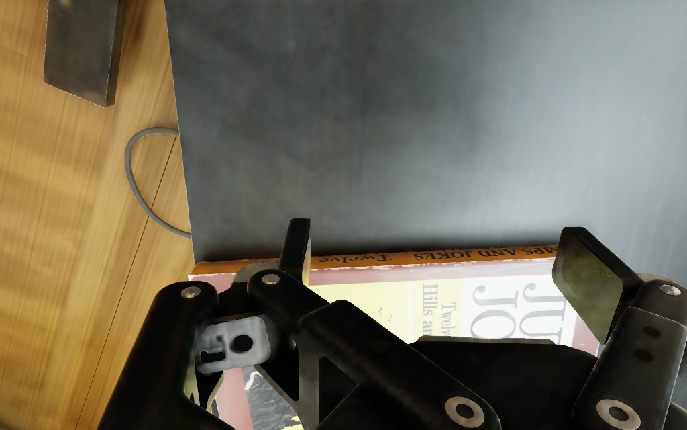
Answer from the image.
- please estimate depth for the surface at (203,400)
I need it in centimetres. Roughly is fine. Digits only.
= 11
- depth from camera for the surface at (540,232)
I need it in centimetres. Roughly is fine. Digits only.
= 20
- Give the depth of the surface at (314,239) relative to the camera. I need it in centimetres. Roughly is fine. Digits only.
= 20
- What's the camera's distance to the surface at (507,279)? I need it in centimetres. Roughly is fine. Digits only.
= 19
- How far does the surface at (257,176) lie from the point of view of this shot? I need it in centimetres. Roughly is fine. Digits only.
= 19
- How far does the camera sit from the surface at (233,76)? I need it in centimetres. Roughly is fine. Digits only.
= 18
- In this image, is the surface at (599,166) over 10cm away from the camera? (yes/no)
= Yes
